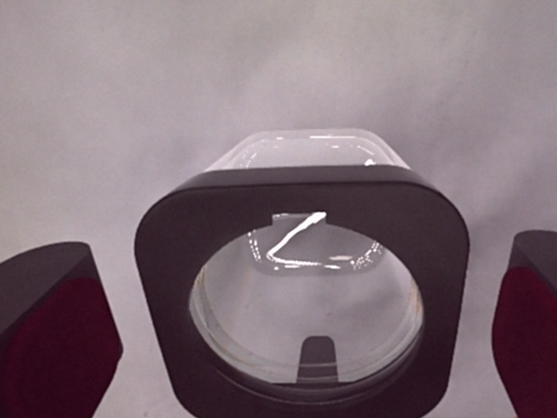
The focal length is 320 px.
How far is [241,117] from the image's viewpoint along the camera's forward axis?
0.456 feet

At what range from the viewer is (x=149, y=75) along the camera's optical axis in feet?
0.452

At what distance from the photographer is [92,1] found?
130 mm

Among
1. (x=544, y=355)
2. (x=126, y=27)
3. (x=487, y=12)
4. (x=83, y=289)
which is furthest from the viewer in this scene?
(x=126, y=27)

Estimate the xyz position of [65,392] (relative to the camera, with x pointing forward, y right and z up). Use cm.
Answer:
(7.2, -4.3, -3.8)

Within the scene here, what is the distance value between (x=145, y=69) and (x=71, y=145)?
0.164 ft

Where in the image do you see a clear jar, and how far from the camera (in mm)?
(323,289), 144 mm

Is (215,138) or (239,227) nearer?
(239,227)

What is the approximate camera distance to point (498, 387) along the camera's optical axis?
0.587 ft

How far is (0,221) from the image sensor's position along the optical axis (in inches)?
6.88

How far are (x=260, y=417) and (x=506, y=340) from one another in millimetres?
68

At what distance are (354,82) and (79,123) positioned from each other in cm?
11.9

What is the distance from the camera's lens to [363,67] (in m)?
0.124

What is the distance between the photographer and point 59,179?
0.530ft

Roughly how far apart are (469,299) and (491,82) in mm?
108

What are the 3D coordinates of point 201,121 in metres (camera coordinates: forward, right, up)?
(0.142, -0.032, 0.038)

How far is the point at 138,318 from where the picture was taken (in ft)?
0.620

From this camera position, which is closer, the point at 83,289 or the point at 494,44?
the point at 83,289
